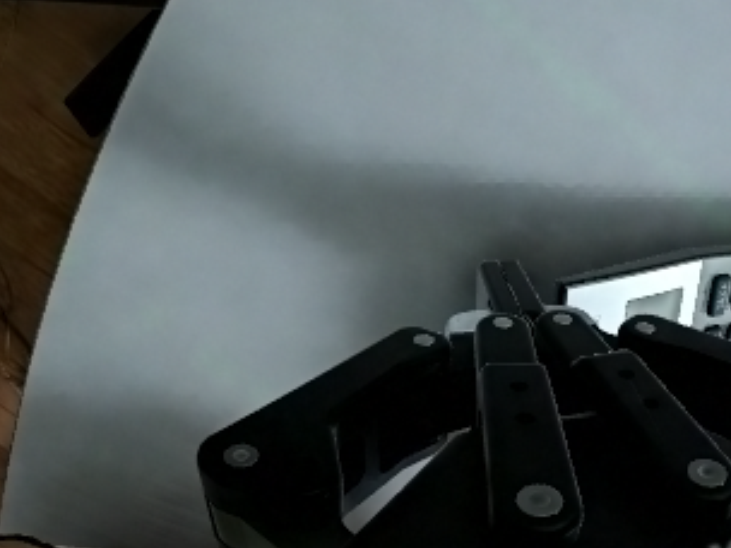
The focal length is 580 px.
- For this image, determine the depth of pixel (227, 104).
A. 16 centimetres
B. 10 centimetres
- A. 16 centimetres
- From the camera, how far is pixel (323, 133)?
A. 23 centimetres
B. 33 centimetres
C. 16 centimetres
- C. 16 centimetres
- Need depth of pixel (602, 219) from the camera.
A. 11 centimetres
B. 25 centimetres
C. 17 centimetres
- C. 17 centimetres
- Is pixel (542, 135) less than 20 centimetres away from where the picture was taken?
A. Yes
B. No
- A. Yes
